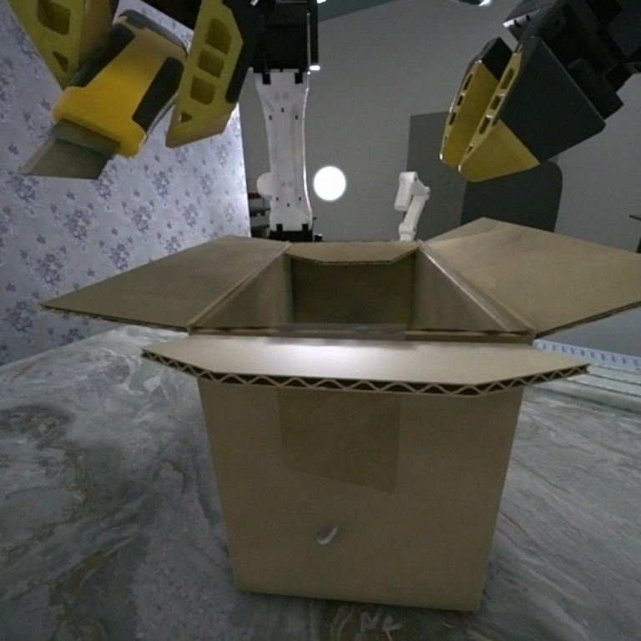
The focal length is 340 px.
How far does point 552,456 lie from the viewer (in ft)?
0.94

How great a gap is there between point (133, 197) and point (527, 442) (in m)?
0.73

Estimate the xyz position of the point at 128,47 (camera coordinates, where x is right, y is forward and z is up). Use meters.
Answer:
(-0.096, 0.171, 0.137)

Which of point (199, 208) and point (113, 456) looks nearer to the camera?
point (113, 456)

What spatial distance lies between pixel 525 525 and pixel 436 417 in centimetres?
16.0

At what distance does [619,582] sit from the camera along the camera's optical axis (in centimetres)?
19.5

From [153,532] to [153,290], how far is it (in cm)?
16.9

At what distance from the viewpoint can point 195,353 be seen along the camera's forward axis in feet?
0.31

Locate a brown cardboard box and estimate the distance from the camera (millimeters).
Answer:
(437, 362), 88 millimeters

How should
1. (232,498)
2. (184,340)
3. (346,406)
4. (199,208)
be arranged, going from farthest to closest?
(199,208), (232,498), (346,406), (184,340)

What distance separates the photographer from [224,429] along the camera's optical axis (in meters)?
0.15

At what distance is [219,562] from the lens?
0.685 feet

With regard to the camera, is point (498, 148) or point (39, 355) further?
point (39, 355)

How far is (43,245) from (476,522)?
0.68m

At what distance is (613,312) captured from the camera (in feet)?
0.40

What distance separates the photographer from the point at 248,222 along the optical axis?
91.8 centimetres

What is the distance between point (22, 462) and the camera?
0.29 meters

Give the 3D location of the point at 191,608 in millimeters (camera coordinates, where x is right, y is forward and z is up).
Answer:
(-70, 186, -157)
